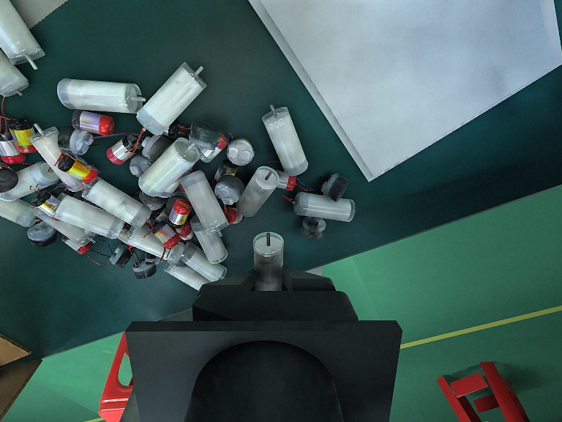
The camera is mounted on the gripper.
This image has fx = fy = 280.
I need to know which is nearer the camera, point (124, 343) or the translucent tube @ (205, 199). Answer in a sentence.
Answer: From the camera's viewpoint, the closer of point (124, 343) and the translucent tube @ (205, 199) is the translucent tube @ (205, 199).
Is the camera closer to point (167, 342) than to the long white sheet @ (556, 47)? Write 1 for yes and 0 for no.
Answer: 1
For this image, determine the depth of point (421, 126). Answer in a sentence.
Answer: Along the camera's viewing axis, point (421, 126) is 22.4 cm out.
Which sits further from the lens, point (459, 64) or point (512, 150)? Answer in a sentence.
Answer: From the camera's viewpoint, the farther of point (512, 150) and point (459, 64) is point (512, 150).
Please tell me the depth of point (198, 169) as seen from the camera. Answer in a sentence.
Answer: Relative to the camera, point (198, 169) sits at a depth of 24.6 cm.
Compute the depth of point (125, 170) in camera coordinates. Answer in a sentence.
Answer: The z-distance from the camera to point (125, 170) is 24.6 cm.
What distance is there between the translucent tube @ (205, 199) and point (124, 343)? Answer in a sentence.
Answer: The segment joining the translucent tube @ (205, 199) and point (124, 343) has a length of 157.7 cm.
